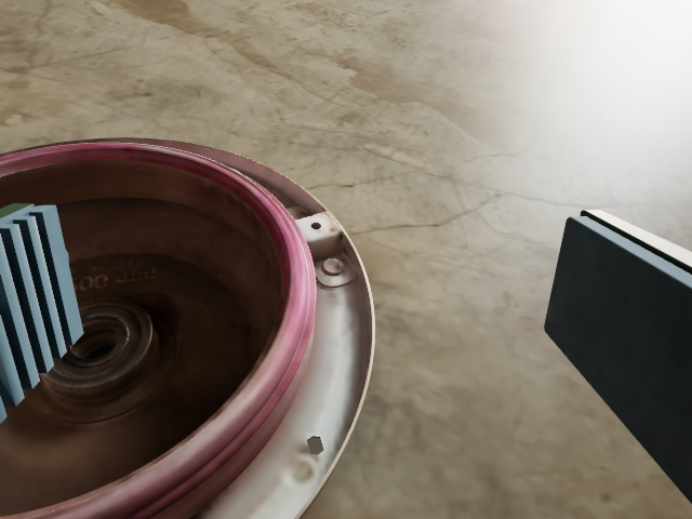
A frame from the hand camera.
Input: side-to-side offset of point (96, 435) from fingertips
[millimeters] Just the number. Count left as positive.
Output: 74
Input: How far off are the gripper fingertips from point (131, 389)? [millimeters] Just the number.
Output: 115
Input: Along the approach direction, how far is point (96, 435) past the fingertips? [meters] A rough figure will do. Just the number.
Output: 0.05
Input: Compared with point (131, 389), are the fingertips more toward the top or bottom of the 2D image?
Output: top
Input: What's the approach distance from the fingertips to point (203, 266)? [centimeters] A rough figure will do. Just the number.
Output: 12
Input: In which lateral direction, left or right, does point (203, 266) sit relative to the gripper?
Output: left
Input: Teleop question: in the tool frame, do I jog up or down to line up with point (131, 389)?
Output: down
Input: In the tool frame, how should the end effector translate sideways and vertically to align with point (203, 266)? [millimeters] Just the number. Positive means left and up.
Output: (53, -47)
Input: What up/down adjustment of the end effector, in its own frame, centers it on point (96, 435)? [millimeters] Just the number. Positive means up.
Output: -77
